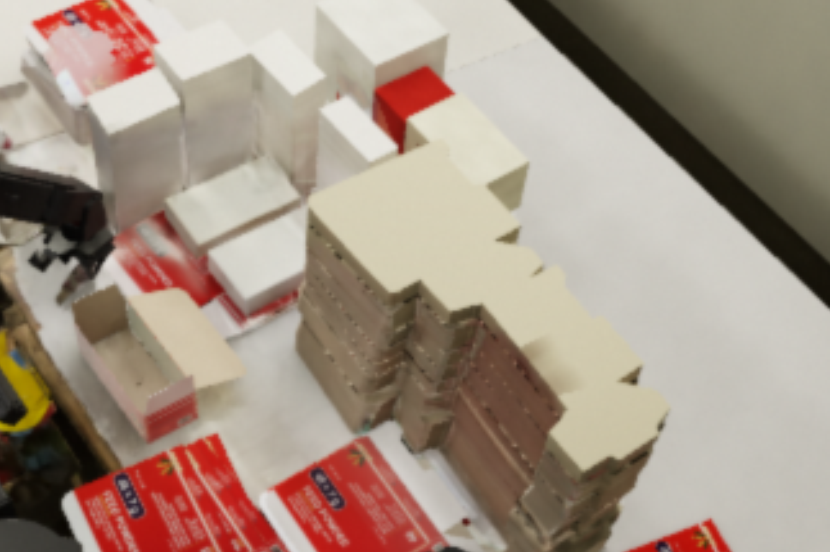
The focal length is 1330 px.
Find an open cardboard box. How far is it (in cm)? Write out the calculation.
Pixel: (116, 355)
Endpoints: (108, 287), (197, 406)
Span in pixels = sqrt((197 - 108)**2 + (406 - 287)**2) = 149 px
Actual span ~ 25.3 cm
Depth = focal length * actual span / span in pixels = 1330 * 25.3 / 149 = 225.8 cm
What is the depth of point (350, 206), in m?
2.078
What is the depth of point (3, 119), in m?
2.554
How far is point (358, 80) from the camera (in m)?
2.595
